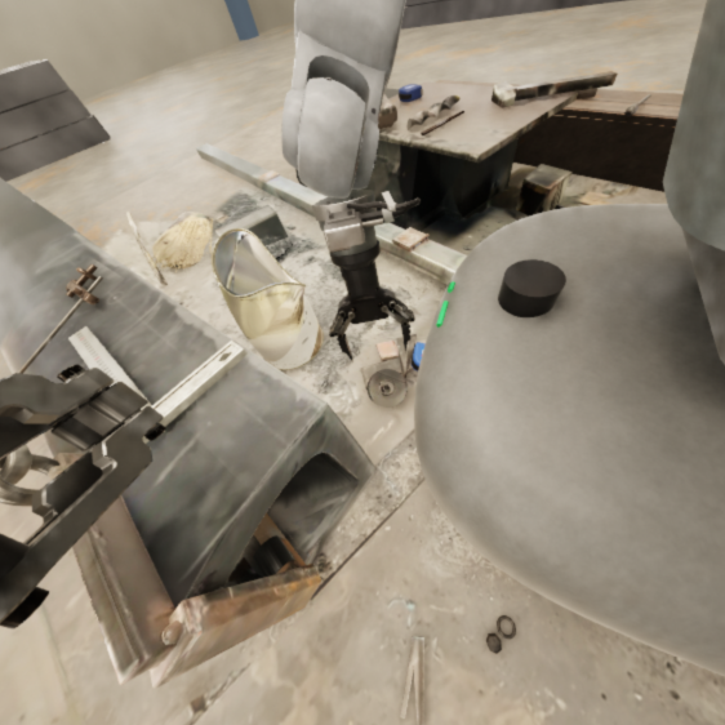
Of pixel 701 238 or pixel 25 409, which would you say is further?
pixel 701 238

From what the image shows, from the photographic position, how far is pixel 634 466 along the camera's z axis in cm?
18.4

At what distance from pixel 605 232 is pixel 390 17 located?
330 millimetres

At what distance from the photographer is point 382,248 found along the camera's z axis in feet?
2.690

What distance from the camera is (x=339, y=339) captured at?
0.458 meters

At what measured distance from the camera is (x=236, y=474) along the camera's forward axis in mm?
233

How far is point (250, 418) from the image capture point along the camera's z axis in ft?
0.854

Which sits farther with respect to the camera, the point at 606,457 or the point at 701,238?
the point at 606,457

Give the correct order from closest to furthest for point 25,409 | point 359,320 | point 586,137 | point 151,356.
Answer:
1. point 25,409
2. point 151,356
3. point 359,320
4. point 586,137

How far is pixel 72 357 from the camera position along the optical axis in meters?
0.399

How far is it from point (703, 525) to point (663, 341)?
0.159 metres

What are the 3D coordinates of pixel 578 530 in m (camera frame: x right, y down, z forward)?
(0.162, 0.126, 0.178)

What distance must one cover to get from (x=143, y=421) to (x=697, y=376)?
1.229ft

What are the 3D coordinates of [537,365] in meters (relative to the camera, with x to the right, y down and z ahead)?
(0.174, 0.006, 0.249)

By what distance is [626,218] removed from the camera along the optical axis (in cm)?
34.4

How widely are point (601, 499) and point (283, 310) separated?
532mm

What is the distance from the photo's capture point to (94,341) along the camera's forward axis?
0.382 metres
